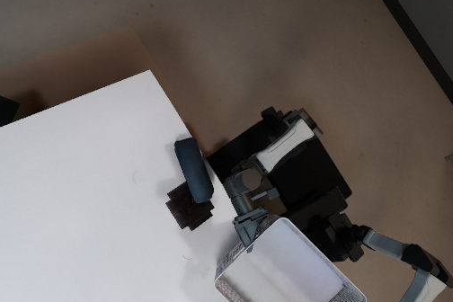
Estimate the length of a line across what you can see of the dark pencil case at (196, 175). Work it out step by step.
Physical span ≈ 21.2 cm
Edge pixels: (183, 139), (205, 201)
Span in the image = √((205 − 183)² + (201 − 139)²) = 66 px
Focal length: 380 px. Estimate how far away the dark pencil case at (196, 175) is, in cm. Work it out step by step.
Depth = focal length × physical span / span in the image = 380 × 21.2 / 66 = 122.1 cm
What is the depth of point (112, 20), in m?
2.27
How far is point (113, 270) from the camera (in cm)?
108.9
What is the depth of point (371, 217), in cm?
255.7
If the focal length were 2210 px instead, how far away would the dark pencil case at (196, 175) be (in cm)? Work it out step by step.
Depth = focal length × physical span / span in the image = 2210 × 21.2 / 66 = 709.9 cm
